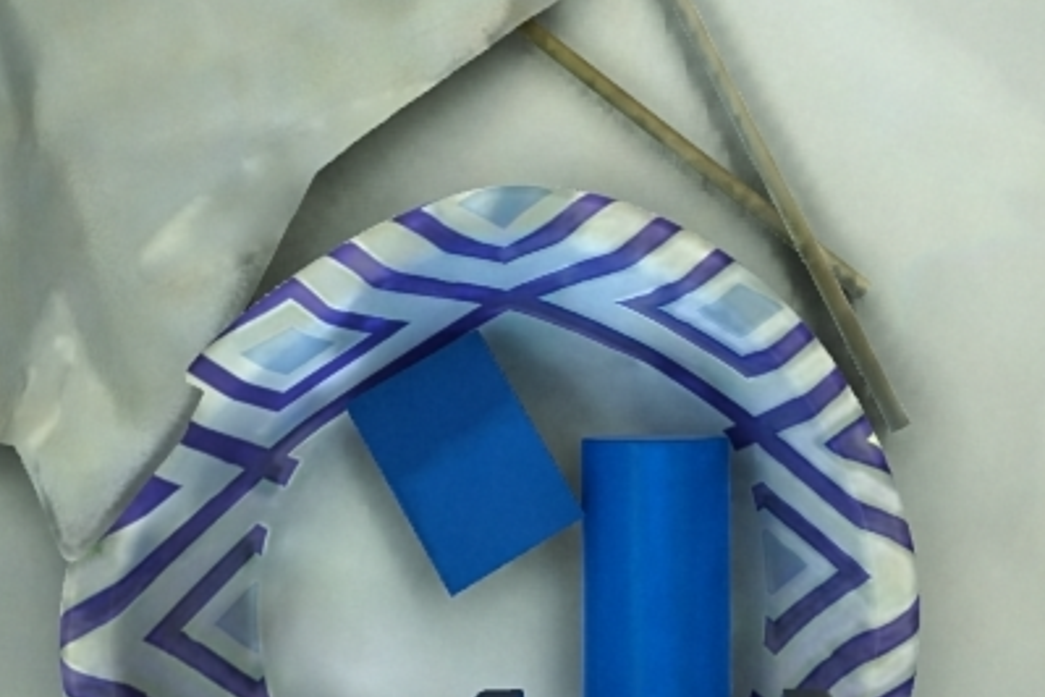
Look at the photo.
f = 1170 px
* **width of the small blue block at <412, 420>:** 1.1 in.
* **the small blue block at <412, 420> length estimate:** 1.6 in.
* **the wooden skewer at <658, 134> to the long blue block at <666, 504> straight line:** 3.1 in.
